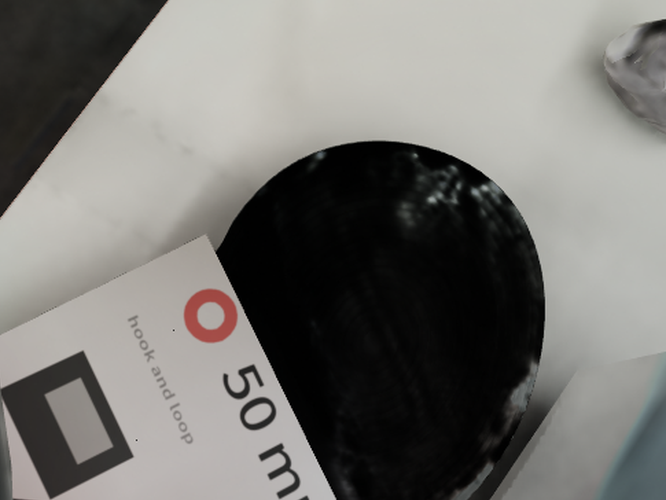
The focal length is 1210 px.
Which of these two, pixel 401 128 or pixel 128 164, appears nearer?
pixel 128 164

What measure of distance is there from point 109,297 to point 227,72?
157mm

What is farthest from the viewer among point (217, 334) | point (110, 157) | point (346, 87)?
point (346, 87)

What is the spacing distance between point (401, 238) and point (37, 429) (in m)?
0.187

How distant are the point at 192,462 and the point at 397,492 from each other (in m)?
0.095

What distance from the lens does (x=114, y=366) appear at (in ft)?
1.704

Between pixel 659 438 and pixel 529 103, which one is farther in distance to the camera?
pixel 529 103

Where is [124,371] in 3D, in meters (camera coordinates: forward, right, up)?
(0.520, -0.089, -0.052)

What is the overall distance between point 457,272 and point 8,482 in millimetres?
497

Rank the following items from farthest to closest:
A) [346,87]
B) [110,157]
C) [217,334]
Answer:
[346,87] > [110,157] > [217,334]

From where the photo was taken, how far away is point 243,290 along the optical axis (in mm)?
548

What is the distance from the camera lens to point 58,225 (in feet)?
1.921

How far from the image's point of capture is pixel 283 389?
0.544m

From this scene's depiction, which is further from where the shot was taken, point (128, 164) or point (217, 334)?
point (128, 164)

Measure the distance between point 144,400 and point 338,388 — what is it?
8.8 centimetres

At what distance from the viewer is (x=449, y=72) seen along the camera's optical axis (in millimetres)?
661

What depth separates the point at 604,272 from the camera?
0.664m

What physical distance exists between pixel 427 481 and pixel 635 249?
0.202 m

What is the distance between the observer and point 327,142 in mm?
633

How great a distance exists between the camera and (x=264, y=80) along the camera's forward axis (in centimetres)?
63.0

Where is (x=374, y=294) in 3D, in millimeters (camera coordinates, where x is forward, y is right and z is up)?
(565, 19, -21)

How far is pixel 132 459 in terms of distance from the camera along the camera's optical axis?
1.692ft

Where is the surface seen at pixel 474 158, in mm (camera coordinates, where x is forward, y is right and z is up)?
(655, 77, 50)
